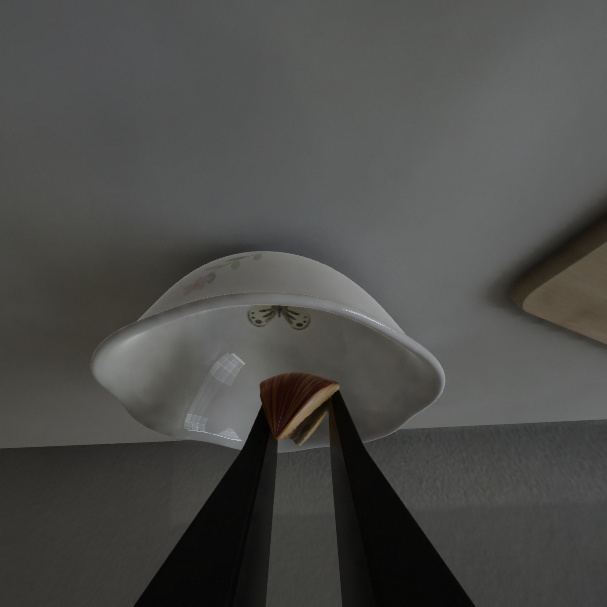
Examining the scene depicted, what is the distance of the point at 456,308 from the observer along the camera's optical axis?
0.459 feet

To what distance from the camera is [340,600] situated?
0.212 meters

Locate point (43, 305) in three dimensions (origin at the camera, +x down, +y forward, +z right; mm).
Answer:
(1, 137, -146)

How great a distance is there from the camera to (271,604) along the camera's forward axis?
0.216 meters

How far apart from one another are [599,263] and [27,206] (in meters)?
0.237

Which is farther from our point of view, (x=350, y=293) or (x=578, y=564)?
(x=578, y=564)

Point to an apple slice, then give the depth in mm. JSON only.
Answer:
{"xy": [303, 404], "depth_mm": 68}

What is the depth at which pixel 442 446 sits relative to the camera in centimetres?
27.6

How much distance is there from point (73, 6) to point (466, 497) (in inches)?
15.28

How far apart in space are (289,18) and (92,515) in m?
0.443

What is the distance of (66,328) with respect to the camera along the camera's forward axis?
152 mm

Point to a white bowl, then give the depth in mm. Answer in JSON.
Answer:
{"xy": [210, 319], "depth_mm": 128}

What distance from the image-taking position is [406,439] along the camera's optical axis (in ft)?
0.936

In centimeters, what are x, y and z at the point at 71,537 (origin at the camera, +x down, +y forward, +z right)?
(25.0, 26.7, -24.8)

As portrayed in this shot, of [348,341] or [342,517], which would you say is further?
[348,341]

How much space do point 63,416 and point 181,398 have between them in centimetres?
24.4

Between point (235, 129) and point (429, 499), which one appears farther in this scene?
point (429, 499)

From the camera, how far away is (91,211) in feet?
0.321

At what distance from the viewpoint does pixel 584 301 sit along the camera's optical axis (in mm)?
122
